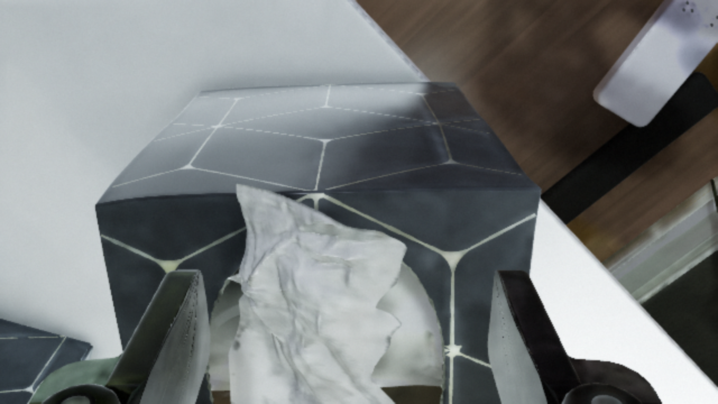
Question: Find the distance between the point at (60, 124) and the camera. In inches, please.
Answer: Approximately 11.3 in.

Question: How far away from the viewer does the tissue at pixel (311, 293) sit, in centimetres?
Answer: Approximately 14.2 cm.

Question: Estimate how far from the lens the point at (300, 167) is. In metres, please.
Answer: Approximately 0.179 m.

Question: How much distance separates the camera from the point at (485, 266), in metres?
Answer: Approximately 0.171 m.

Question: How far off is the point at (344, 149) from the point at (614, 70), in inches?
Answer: Approximately 36.8 in.

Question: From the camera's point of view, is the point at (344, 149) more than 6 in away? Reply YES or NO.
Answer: YES.

